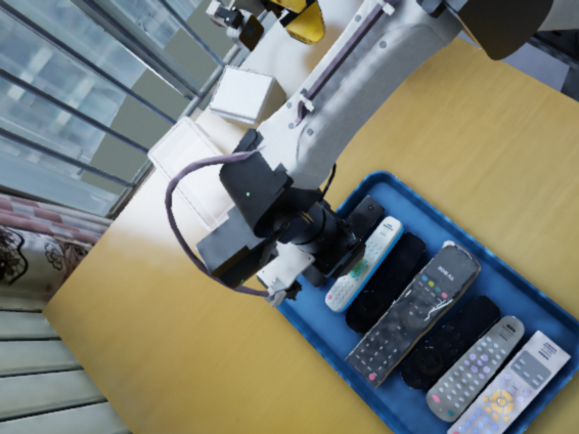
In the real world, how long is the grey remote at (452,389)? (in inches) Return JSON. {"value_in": 6.2}
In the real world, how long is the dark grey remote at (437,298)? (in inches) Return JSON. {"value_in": 8.6}
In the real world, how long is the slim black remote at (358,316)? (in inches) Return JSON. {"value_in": 6.1}
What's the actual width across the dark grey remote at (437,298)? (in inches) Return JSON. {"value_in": 2.3}
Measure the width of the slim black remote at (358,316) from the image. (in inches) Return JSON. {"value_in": 1.6}
